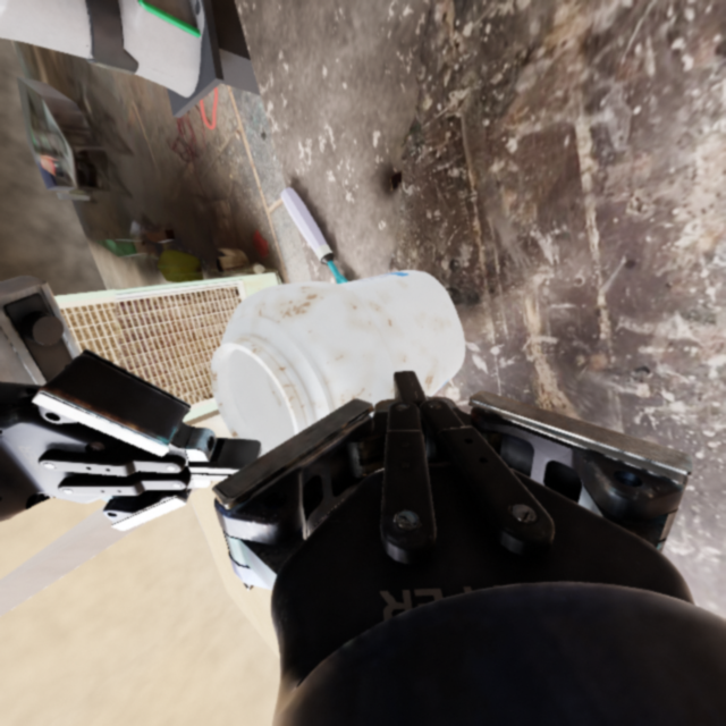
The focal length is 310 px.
The point at x=607, y=579 — depth (centimetres)? Round it. 6 cm.
how far away is the point at x=513, y=428 from the camera in this shot
(Unit: centimetres) Round it. 11 cm.
For this image, determine the depth of the putty knife at pixel x=320, y=244. (Unit: centimetres) Round it. 40 cm.
The point at x=109, y=1 and the point at x=290, y=331: which is further from the camera? The point at x=109, y=1.
Find the distance between the point at x=335, y=563 and the camera. (Unit: centimetres) Round it. 7 cm.
I want to know how far the putty knife at pixel x=320, y=244 is from the point at x=109, y=1. (Unit: centimetres) Round it. 41 cm.
What is the distance between the camera and the point at x=512, y=454 (centimetres)? Round it. 12 cm.
Would you say the point at x=124, y=295 sits under 70 cm away from the camera? (yes/no) No.
